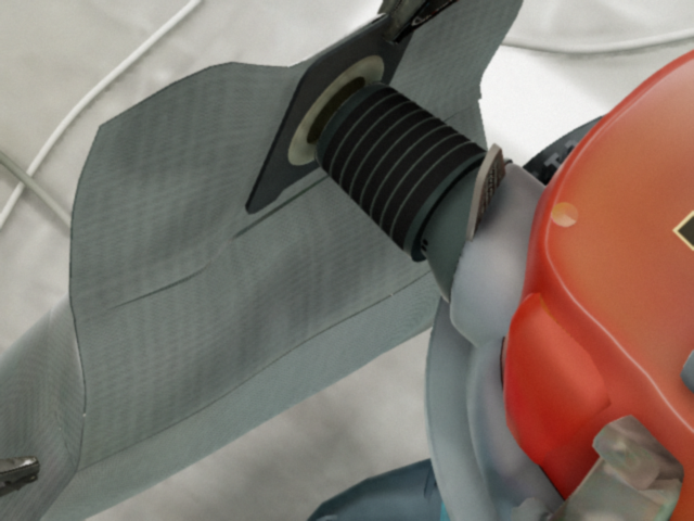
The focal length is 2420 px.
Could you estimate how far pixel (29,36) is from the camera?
about 1.50 meters

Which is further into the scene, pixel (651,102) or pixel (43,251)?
pixel (43,251)

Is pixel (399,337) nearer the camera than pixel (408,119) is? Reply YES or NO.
NO

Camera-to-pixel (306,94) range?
about 1.03 meters

